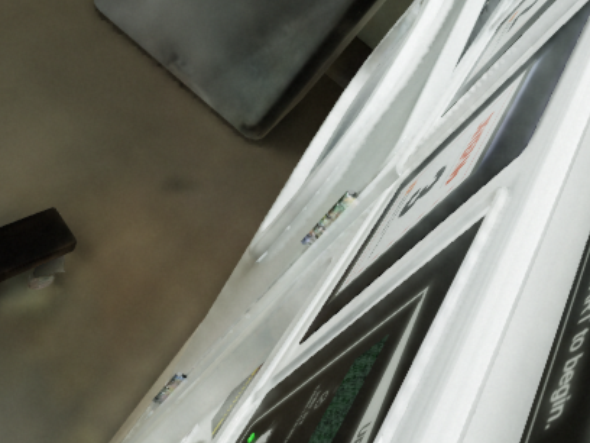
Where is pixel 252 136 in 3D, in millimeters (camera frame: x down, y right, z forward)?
(-169, -84, 1694)

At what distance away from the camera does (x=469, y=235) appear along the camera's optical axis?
21.8 cm

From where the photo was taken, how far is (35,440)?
3.983ft

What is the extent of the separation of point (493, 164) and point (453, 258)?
5.3cm

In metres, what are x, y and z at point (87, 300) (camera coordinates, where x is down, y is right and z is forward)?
(0.125, -0.330, 1.365)

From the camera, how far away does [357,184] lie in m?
0.558

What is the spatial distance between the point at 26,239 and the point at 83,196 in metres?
0.227

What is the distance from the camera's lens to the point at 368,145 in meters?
0.629

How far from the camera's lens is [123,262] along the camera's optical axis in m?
1.432

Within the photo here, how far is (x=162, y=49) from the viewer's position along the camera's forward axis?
1.671 meters

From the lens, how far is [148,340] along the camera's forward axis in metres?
1.377

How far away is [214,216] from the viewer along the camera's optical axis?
1572 millimetres

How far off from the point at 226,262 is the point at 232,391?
0.976 m

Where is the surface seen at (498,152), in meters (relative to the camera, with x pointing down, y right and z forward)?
(-0.021, 0.063, 0.264)

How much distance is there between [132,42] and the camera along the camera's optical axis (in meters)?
1.708

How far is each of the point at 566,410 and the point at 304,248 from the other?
491mm

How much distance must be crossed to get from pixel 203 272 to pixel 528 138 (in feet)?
4.195
